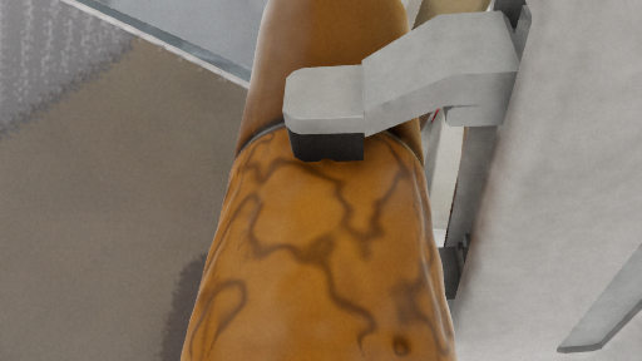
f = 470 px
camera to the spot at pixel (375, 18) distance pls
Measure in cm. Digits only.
15.6

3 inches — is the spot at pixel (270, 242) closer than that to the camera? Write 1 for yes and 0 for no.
0

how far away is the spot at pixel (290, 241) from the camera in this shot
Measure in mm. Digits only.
97

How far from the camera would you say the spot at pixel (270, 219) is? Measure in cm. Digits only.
10.2

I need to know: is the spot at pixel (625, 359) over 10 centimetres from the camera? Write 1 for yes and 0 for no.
1

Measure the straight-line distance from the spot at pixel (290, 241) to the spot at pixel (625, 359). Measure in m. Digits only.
0.142

